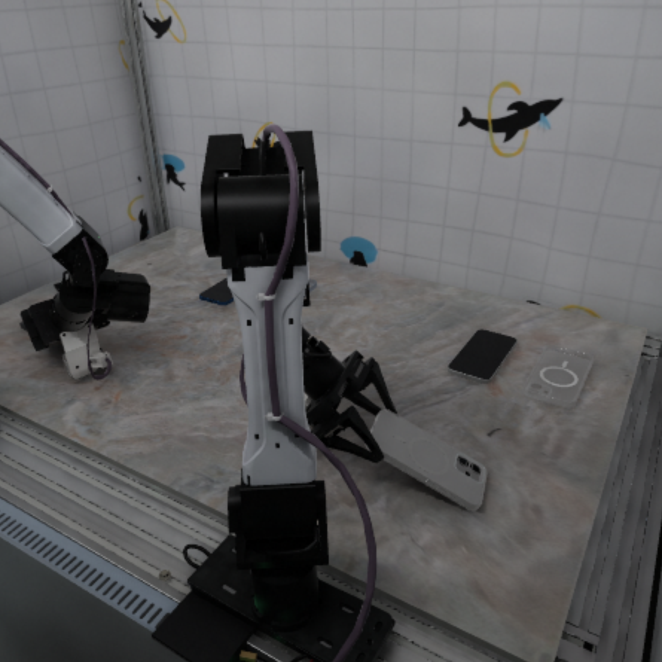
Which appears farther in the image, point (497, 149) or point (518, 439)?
point (497, 149)

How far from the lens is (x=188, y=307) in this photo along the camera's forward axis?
1186 millimetres

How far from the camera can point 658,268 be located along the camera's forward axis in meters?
1.068

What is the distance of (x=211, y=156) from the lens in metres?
0.492

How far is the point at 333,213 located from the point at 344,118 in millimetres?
208

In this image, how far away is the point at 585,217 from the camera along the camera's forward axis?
109.0 centimetres

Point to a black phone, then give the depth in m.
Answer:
(493, 345), 1.033 m

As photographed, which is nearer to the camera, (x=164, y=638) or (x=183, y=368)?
(x=164, y=638)

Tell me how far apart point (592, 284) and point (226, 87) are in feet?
2.835

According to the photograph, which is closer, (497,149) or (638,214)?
(638,214)

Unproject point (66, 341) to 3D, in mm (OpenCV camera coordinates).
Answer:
(-410, 15, 948)

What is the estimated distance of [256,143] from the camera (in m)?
1.365

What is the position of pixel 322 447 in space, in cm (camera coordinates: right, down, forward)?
(-0.8, 9.5, 51.4)

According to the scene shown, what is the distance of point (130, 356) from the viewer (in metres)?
1.036

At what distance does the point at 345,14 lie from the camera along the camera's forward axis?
1136 mm

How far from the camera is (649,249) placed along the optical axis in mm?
1061

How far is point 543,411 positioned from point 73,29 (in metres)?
1.187

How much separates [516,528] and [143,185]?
4.019ft
